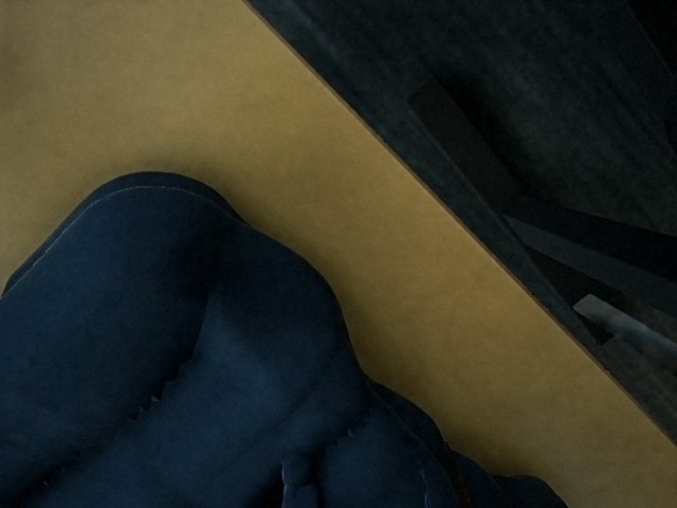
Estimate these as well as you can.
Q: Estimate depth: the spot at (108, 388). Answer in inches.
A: Approximately 4.5in.
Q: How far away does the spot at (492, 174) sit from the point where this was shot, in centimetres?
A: Around 86.4cm.
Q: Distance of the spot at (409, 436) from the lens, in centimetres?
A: I'd say 11.9cm.
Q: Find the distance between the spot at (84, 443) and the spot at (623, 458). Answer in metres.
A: Around 0.181m.
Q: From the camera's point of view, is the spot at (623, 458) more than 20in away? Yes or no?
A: no
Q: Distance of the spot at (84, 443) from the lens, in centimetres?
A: About 12.6cm.
